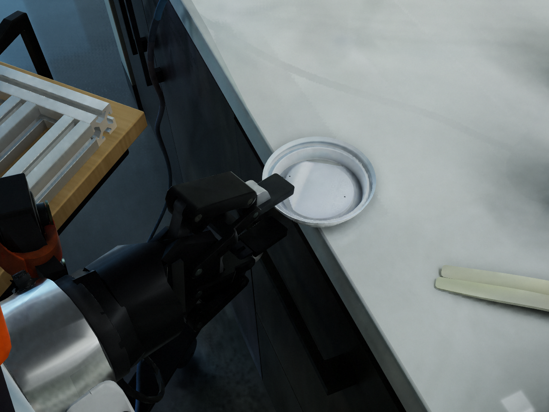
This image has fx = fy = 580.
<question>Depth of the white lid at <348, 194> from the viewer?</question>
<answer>About 481 millimetres.</answer>
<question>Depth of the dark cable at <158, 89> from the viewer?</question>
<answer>About 822 millimetres.</answer>
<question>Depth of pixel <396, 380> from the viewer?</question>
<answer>About 409 millimetres.</answer>
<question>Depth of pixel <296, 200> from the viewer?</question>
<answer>About 478 millimetres.</answer>
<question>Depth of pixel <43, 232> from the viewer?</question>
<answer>About 384 millimetres.</answer>
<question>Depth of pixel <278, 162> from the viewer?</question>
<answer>About 492 millimetres.</answer>
